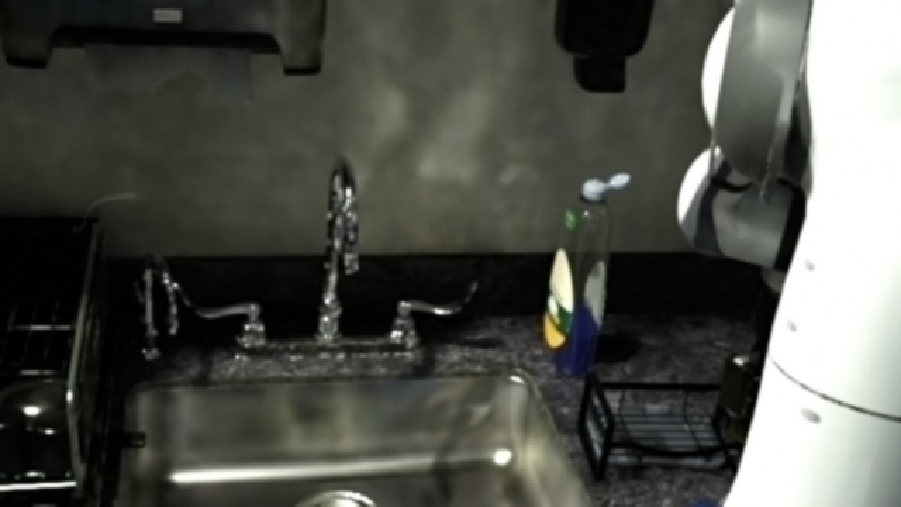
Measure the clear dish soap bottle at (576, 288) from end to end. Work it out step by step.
True size ≈ 24.3 cm
Endpoints: (563, 372), (592, 198)
Size in pixels = sqrt((592 - 563)^2 + (372 - 198)^2) = 176 px
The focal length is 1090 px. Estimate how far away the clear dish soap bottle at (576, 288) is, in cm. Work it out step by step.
Depth = focal length * true size / size in pixels = 1090 * 24.3 / 176 = 150.5 cm
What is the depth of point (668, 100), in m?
1.508
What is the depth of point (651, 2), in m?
1.324
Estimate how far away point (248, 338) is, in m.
1.420
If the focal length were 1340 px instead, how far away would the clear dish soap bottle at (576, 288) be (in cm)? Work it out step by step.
Depth = focal length * true size / size in pixels = 1340 * 24.3 / 176 = 185.0 cm
